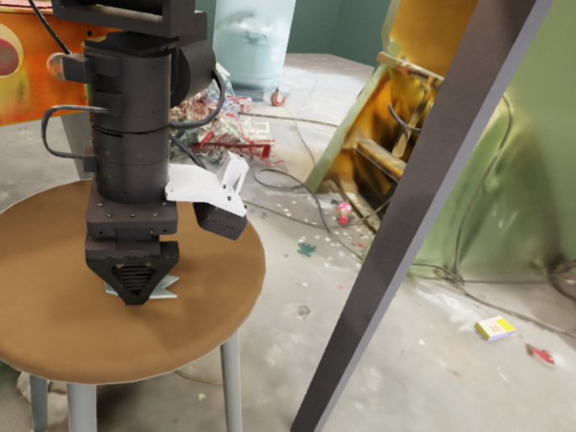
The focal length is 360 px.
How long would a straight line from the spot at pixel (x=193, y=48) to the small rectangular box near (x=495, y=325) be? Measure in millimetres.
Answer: 1176 mm
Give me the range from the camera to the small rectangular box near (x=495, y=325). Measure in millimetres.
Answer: 1134 mm
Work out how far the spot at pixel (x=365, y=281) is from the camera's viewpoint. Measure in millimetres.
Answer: 499 mm
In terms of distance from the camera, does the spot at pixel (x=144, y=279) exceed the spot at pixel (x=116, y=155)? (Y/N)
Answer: Y
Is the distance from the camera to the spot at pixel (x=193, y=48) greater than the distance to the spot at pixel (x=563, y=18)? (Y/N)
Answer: N
